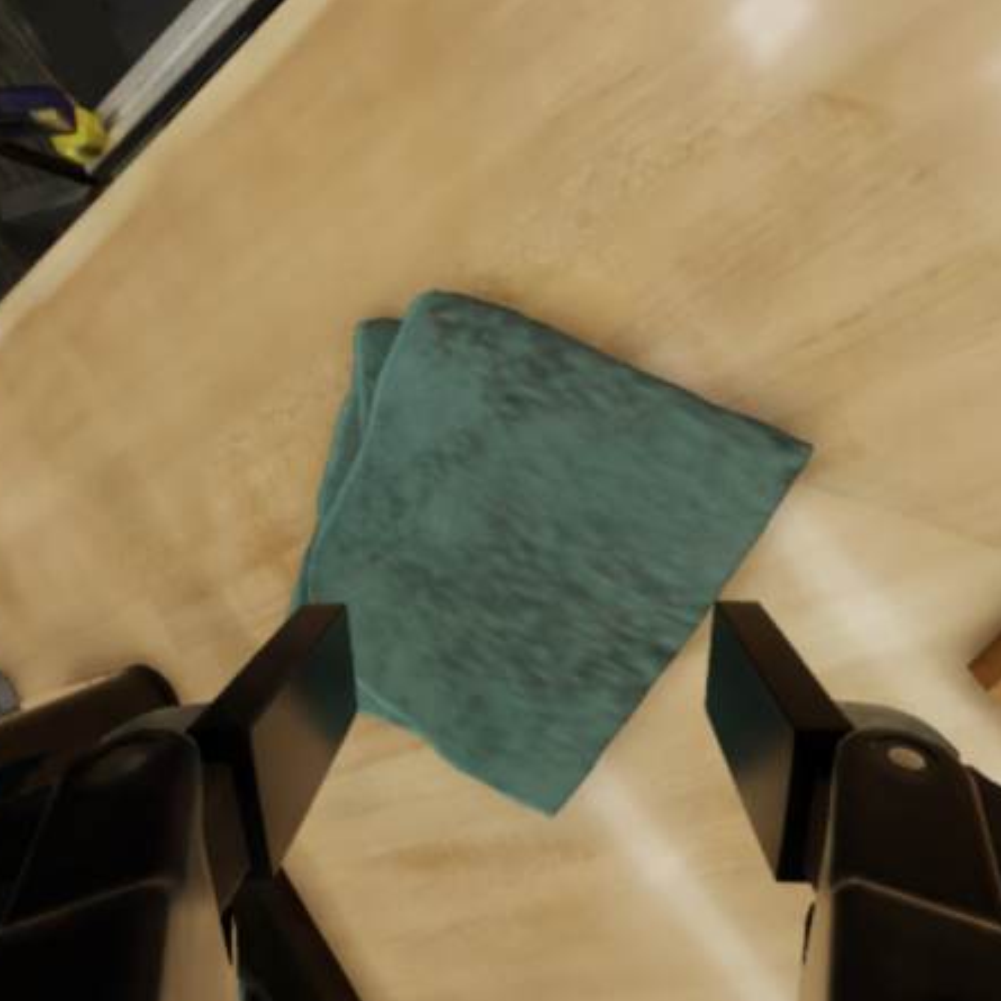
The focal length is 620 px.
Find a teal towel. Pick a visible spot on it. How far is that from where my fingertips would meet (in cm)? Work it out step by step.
Where the fingertips would meet: at (527, 644), depth ≈ 11.2 cm
Teal towel: at (545, 453), depth ≈ 26.0 cm
Ahead = object depth - fingertip depth = 26.0 - 11.2 = 14.8 cm
Right of the fingertips ≈ 0.4 cm
Down from the fingertips ≈ -5.4 cm
Total distance = sqrt(ahead^2 + right^2 + down^2) = sqrt(14.8^2 + 0.4^2 + (-5.4)^2) = 15.8 cm
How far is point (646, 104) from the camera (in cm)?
24.7
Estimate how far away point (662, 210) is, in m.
0.25
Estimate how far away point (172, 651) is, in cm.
39.8
